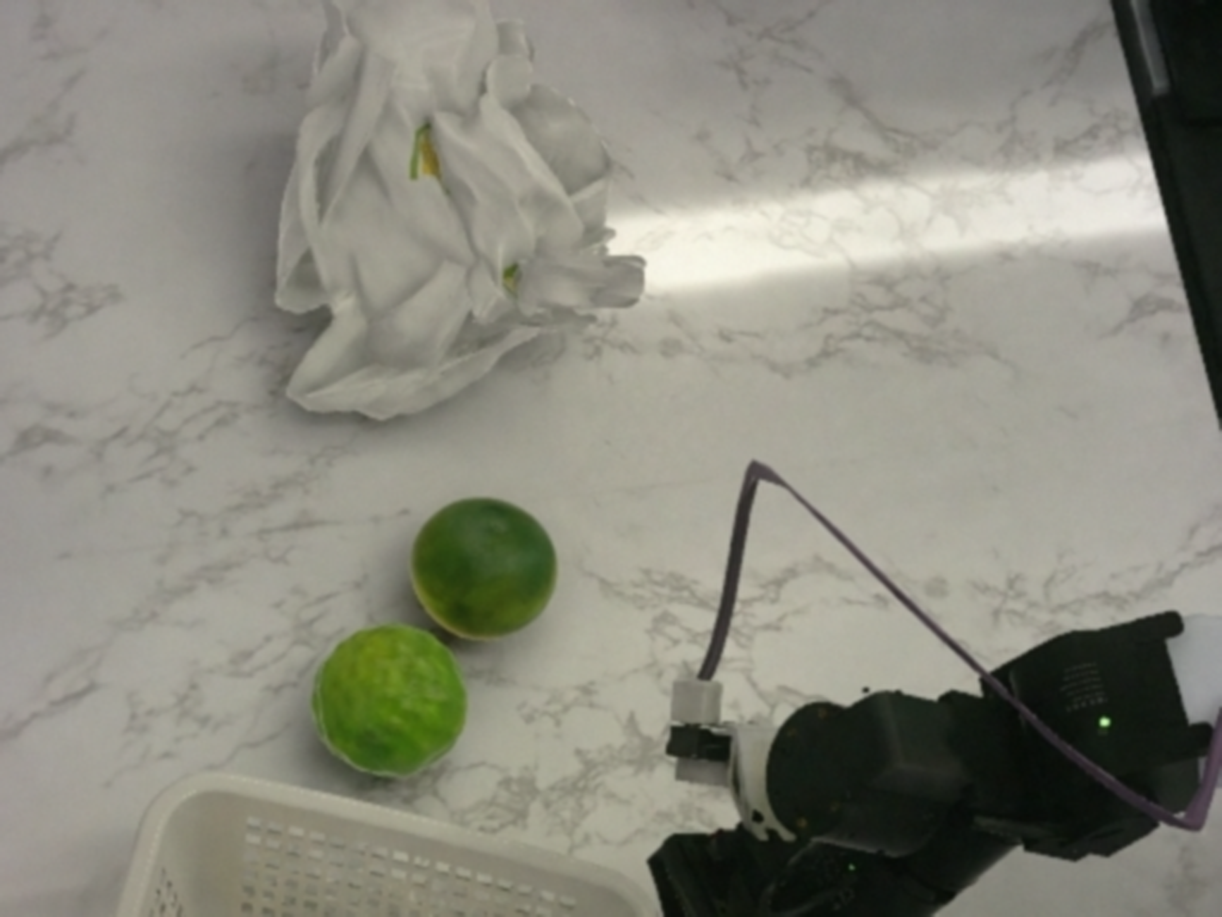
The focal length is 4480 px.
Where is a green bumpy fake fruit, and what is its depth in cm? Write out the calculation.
Pixel: (411, 715)
Endpoints: (310, 699), (467, 699)
Size in the image = 467 - 310 = 157 px
True size ≈ 7.8 cm
Depth = focal length * true size / size in the image = 4480 * 7.8 / 157 = 222.6 cm
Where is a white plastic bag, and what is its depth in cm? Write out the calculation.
Pixel: (490, 173)
Endpoints: (281, 210), (608, 210)
Size in the image = 608 - 281 = 327 px
True size ≈ 17.1 cm
Depth = focal length * true size / size in the image = 4480 * 17.1 / 327 = 234.3 cm
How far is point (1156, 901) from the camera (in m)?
2.246
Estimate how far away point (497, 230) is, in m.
2.285
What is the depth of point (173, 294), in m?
2.381
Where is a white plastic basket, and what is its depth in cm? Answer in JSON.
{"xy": [192, 817], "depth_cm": 213.8}
